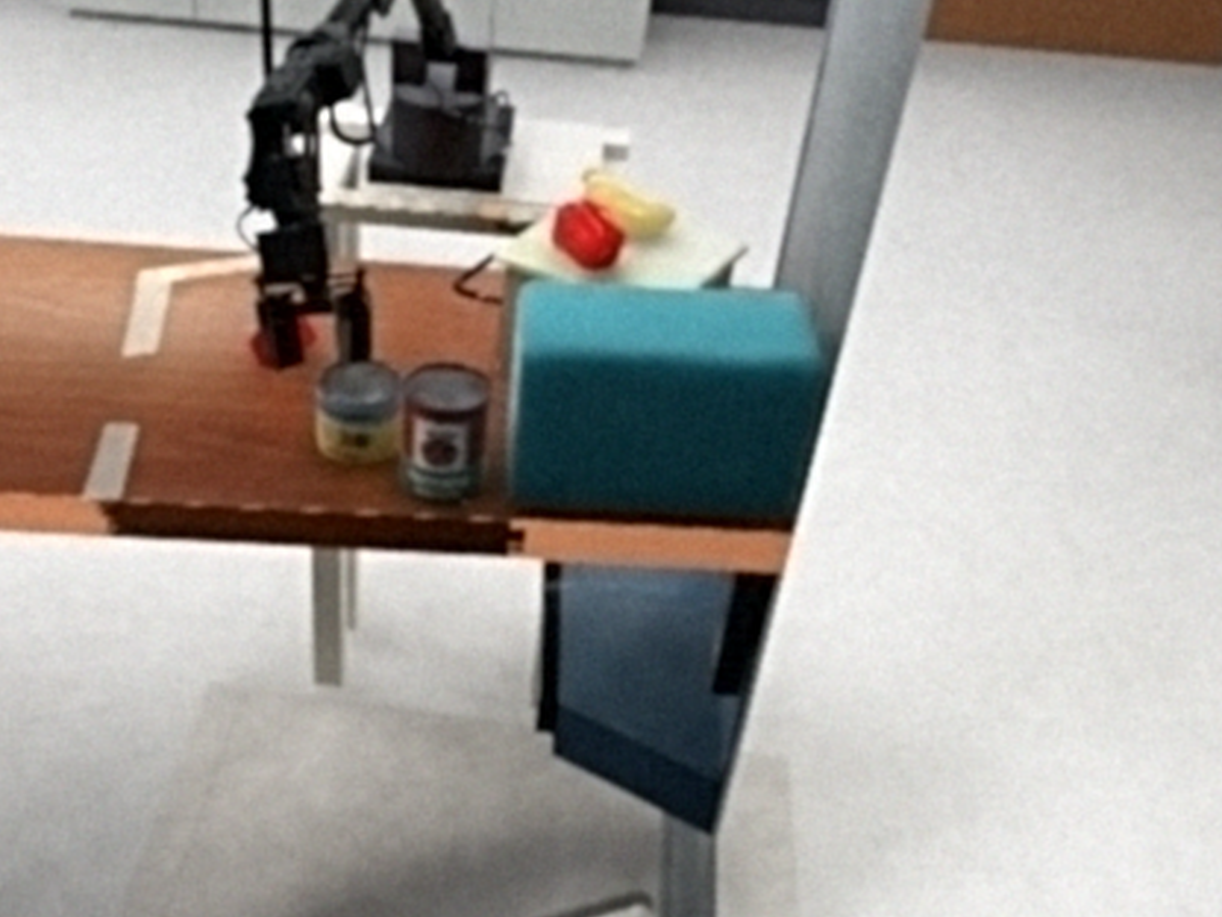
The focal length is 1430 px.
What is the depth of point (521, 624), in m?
2.11
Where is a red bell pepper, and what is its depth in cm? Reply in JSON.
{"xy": [588, 221], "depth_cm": 110.9}
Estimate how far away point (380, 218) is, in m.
1.43
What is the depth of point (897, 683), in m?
2.05
